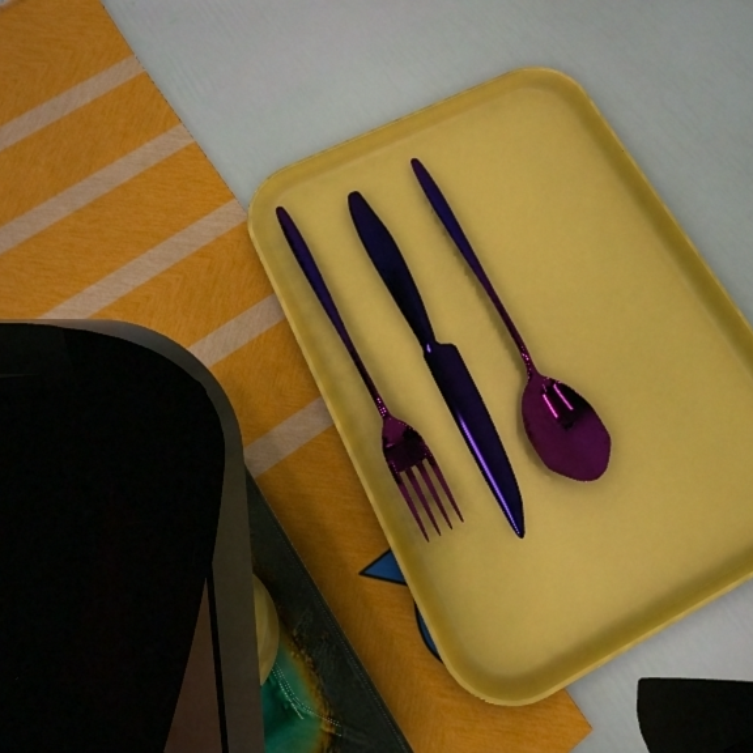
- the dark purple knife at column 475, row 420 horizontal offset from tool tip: Right by 1.7cm
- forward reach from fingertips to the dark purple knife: 14.1cm
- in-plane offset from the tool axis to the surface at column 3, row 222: Left by 26.9cm, then up by 13.3cm
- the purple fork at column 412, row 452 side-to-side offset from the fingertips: Left by 1.6cm
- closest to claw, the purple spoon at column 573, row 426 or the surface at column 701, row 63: The purple spoon
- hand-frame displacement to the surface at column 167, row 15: Left by 19.0cm, then up by 28.1cm, then forward by 25.9cm
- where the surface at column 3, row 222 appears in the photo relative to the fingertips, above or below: Above
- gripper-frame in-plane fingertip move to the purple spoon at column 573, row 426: Right by 6.9cm, then up by 2.0cm
